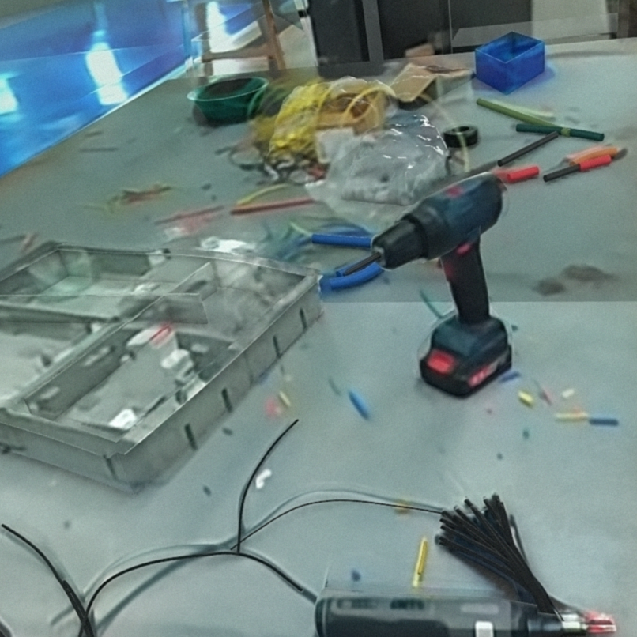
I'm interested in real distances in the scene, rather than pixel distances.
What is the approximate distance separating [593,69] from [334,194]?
0.874 m

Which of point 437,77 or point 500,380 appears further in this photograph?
point 437,77

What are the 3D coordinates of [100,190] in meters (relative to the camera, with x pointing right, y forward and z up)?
(-0.455, 1.606, 0.268)

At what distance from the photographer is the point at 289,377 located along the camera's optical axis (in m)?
0.878

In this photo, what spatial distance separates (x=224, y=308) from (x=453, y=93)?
1076mm

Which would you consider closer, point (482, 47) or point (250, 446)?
point (250, 446)

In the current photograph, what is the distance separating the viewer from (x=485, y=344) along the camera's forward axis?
30.93 inches

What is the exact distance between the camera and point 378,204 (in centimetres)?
129.4

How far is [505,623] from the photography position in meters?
0.508

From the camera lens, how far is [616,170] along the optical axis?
125.4cm

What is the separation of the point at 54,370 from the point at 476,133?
0.934 metres

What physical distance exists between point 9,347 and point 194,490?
453mm

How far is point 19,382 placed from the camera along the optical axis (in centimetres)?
95.9

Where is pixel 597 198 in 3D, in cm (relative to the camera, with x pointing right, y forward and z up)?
(44.5, 116.6, 19.1)

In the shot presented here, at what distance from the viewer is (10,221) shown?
1.522m

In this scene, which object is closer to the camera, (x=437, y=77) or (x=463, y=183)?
(x=463, y=183)

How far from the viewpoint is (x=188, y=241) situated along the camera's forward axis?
1287 mm
